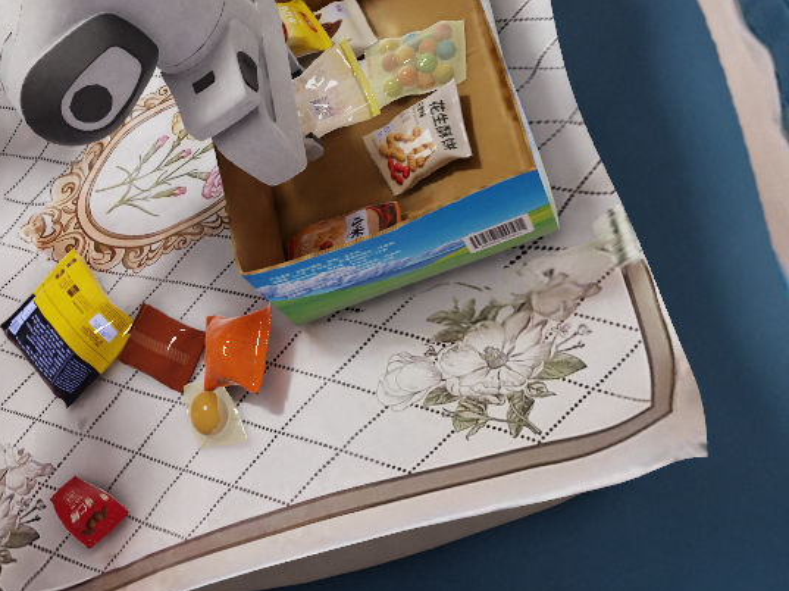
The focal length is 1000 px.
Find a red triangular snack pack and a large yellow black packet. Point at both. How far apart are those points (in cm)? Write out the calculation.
Red triangular snack pack: at (84, 500), depth ≈ 92.8 cm
Large yellow black packet: at (77, 324), depth ≈ 100.6 cm
Difference across the image ≈ 16.6 cm
Depth difference = 100.6 − 92.8 = 7.8 cm
Total distance = √(difference across the image² + depth difference²) = √(16.6² + 7.8²) = 18.3 cm
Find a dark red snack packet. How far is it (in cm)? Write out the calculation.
Pixel: (174, 357)
Opposite edges: (149, 376), (176, 319)
Apparent span = √((176 − 149)² + (376 − 319)²) = 63 px
Actual span ≈ 5.9 cm
Distance = focal length × actual span / apparent span = 1000 × 5.9 / 63 = 93.7 cm
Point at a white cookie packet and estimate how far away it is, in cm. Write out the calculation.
Pixel: (432, 131)
Opposite edges: (377, 166), (462, 116)
Apparent span = √((462 − 377)² + (166 − 116)²) = 99 px
Actual span ≈ 9.0 cm
Distance = focal length × actual span / apparent span = 1000 × 9.0 / 99 = 90.9 cm
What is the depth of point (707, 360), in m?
1.088
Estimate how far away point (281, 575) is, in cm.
112.6
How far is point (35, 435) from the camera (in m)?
1.003
